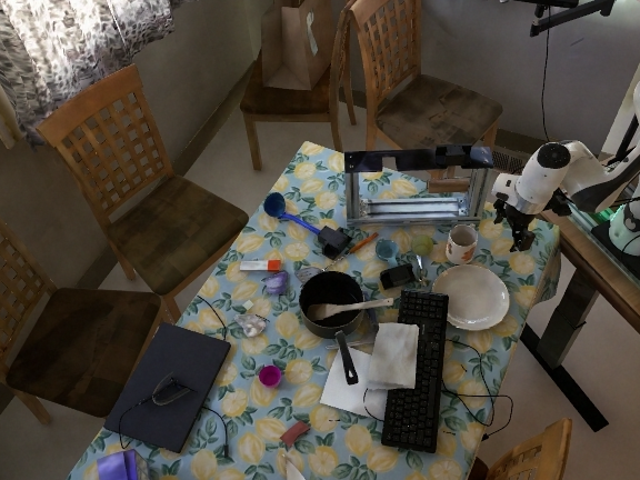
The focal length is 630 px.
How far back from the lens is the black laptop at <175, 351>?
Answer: 1.78 meters
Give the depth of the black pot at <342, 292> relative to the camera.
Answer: 1.88 meters
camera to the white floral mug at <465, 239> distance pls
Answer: 1.93 meters
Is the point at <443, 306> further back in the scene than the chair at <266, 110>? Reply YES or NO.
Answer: NO
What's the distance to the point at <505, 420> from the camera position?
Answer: 2.40 meters
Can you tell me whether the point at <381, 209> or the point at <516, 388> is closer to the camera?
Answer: the point at <381, 209>
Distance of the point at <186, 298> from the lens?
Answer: 2.79 meters
